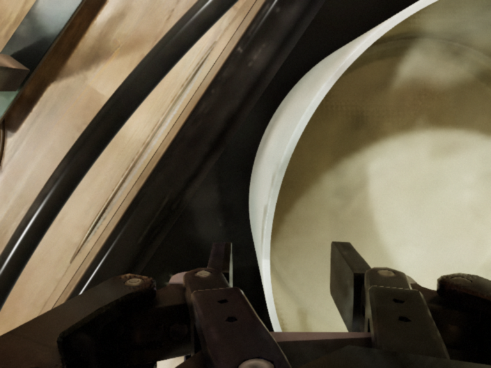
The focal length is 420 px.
Is the oven door at (184, 29) on the left or right of the gripper as seen in the photo?
Answer: left
Is the target, the point at (175, 220), left or right of where the fingers are?
Answer: left
Is 6.2 centimetres more than the distance from the fingertips to the point at (334, 146)? (Y/N)
Answer: N.
Along the direction of approach, how far does the oven door at (184, 29) lie ahead of the tips? Give it in cm. Digits only.
Answer: 18.7
How far should the fingers shift up or down, in the wrist frame, to be in line with the oven door at (184, 29)? Give it in cm. Digits only. Positive means up.
Answer: 13.3
